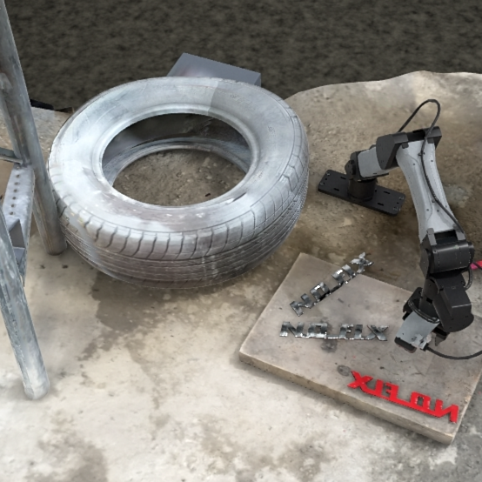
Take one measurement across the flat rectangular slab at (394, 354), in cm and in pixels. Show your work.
Physical size ≈ 45.3 cm
Edges: (268, 303), (475, 387)
Size in pixels = √((475 − 268)² + (387 − 303)²) = 223 px
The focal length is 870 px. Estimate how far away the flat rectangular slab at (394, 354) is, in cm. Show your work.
Depth = focal length × physical size / size in pixels = 870 × 45.3 / 223 = 176.7 cm
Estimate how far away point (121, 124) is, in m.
1.979
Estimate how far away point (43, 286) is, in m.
1.886
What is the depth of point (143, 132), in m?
2.130
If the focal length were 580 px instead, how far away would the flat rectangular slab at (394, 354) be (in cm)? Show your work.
Depth = focal length × physical size / size in pixels = 580 × 45.3 / 223 = 117.8 cm
